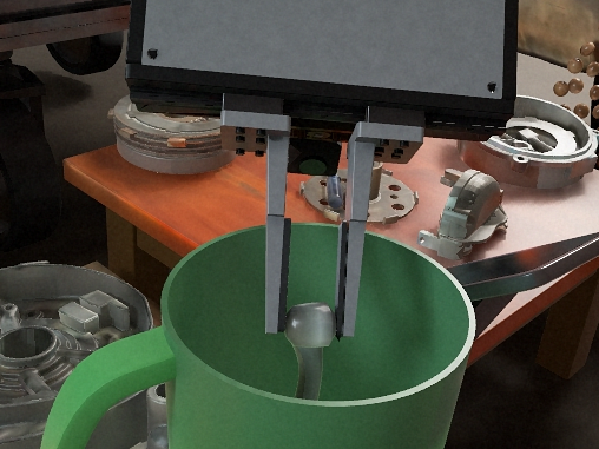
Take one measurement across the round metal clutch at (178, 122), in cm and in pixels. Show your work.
Physical size ~ 6.9 cm
Edges: (127, 113), (215, 129)
Size in the image = sqrt((215 - 127)**2 + (129 - 113)**2) = 89 px
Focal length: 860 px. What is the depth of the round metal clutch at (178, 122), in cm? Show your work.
Depth = focal length * physical size / size in the image = 860 * 6.9 / 89 = 66.7 cm
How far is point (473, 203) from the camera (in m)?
0.590
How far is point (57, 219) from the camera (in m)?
0.795
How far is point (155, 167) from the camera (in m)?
0.656
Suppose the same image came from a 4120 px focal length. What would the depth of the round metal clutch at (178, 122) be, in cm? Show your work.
Depth = focal length * physical size / size in the image = 4120 * 6.9 / 89 = 319.4 cm
